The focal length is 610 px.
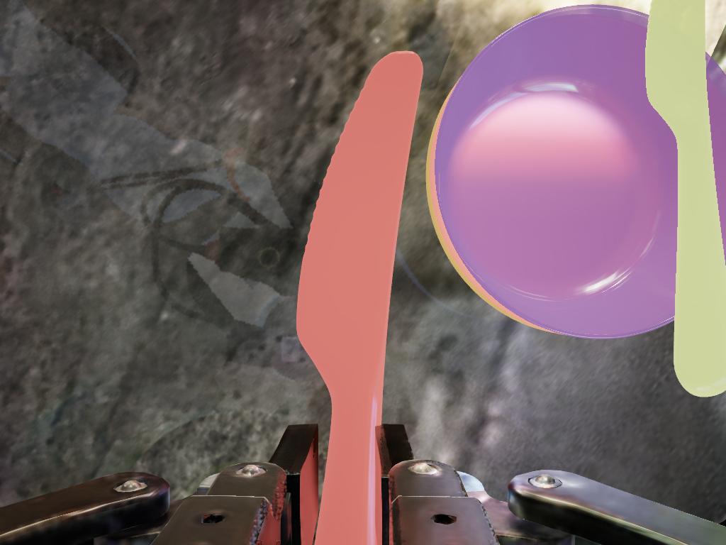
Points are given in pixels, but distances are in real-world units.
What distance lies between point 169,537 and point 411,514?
0.091 feet

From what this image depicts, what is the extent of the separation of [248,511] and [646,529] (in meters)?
0.051

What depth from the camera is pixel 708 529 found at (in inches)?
3.09

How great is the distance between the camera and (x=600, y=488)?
0.306 ft

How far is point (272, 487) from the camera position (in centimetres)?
9.4

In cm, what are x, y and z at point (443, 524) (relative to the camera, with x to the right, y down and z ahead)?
(1.0, 3.0, 7.3)

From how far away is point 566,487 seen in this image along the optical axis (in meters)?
0.094

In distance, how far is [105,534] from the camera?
0.288 feet

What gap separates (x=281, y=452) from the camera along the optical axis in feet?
0.403

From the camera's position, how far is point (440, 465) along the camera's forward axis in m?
0.103

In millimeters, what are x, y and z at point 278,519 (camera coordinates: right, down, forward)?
(-12, 36, 90)

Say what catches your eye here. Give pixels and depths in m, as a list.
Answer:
- salmon-pink knife [353, 349]: 0.142 m
- green knife [690, 113]: 0.214 m

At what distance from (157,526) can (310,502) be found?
3.9cm

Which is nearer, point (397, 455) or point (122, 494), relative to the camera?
point (122, 494)

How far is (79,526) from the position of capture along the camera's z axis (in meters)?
0.085

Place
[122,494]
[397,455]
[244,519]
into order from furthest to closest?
[397,455] > [122,494] > [244,519]

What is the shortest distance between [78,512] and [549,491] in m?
0.068

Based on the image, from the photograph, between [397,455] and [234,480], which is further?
[397,455]
